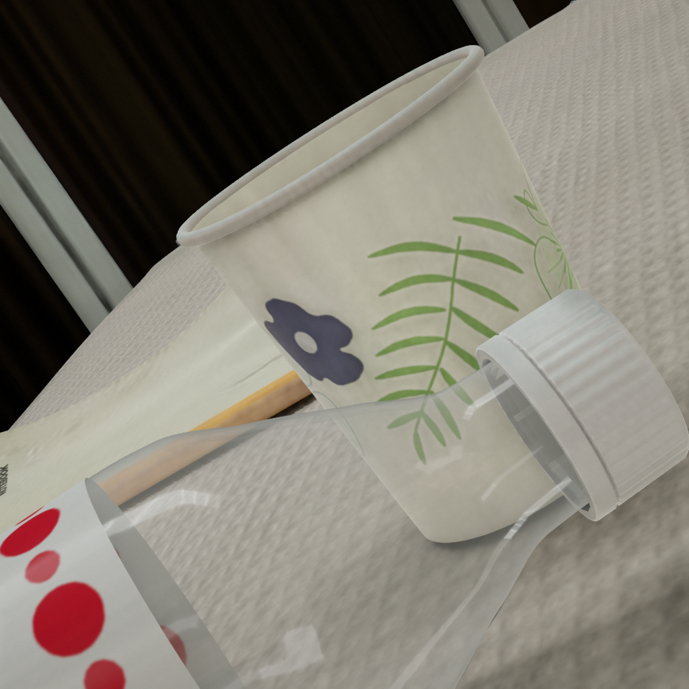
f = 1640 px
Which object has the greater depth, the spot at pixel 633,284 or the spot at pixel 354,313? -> spot at pixel 633,284
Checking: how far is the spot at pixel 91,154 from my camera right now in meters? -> 1.169
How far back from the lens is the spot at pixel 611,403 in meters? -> 0.236
